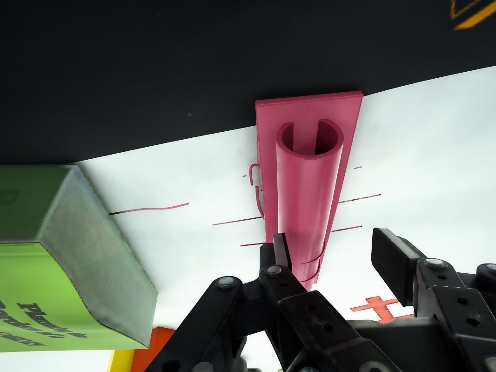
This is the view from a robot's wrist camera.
Moving straight along its axis, the tool tip reaches the level of point column 165, row 315 after 14cm.
The camera sees point column 110, row 273 at a depth of 18cm.
The sideways and vertical offset from the gripper's axis to point column 110, row 273 is 13cm left and 2cm down.
Ignoring sideways offset, point column 138, row 365 is ahead of the fingertips along the gripper's axis by 14cm.
For the arm to point straight at point column 138, row 365, its up/down shift in the gripper's own frame is 22cm down.
Depth aside, aligning with point column 165, row 315 needs a move of 14cm left and 15cm down.
The lateral move that lines the hand up with point column 138, row 365 is 18cm left.
